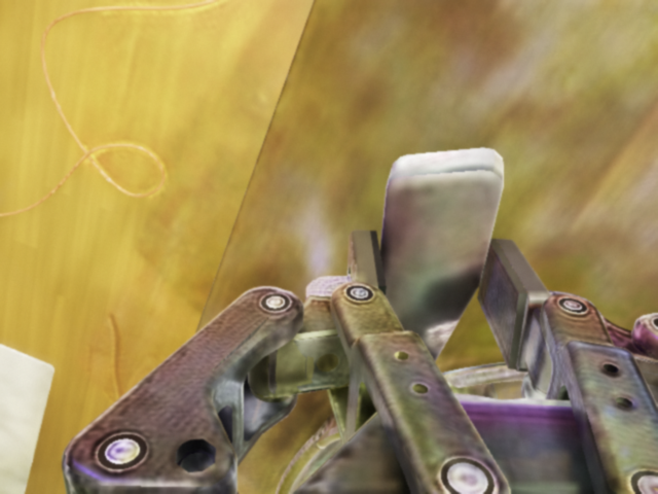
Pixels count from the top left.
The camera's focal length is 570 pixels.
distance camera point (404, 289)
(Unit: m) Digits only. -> 0.172
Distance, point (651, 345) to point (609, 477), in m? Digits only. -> 0.054
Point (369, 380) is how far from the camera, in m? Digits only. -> 0.096
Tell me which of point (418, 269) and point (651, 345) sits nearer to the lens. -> point (651, 345)
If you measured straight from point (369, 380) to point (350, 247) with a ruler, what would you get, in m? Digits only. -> 0.068
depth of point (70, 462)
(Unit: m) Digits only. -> 0.078
